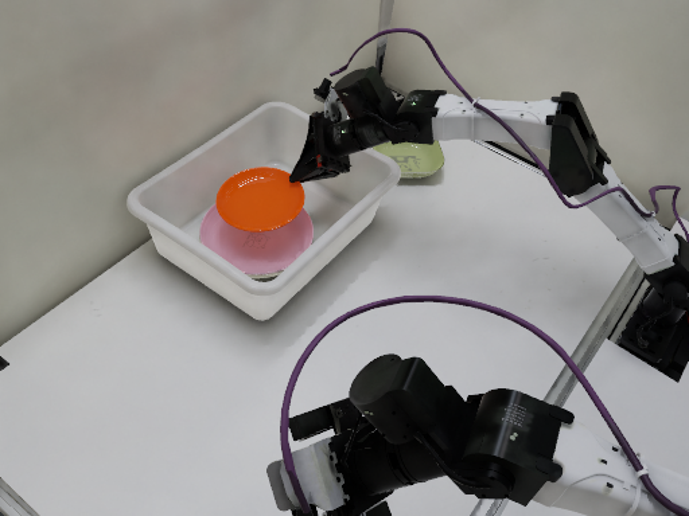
[INFO] camera-to-pixel (435, 272) distance: 1.2 m
[INFO] pixel (354, 73) distance from the orange round plate at pixel (257, 192): 0.3 m
[INFO] pixel (477, 151) observed depth: 1.5 m
[INFO] the orange round plate at pixel (257, 192) depth from viewpoint: 1.2 m
[INFO] depth reading for pixel (354, 73): 1.1 m
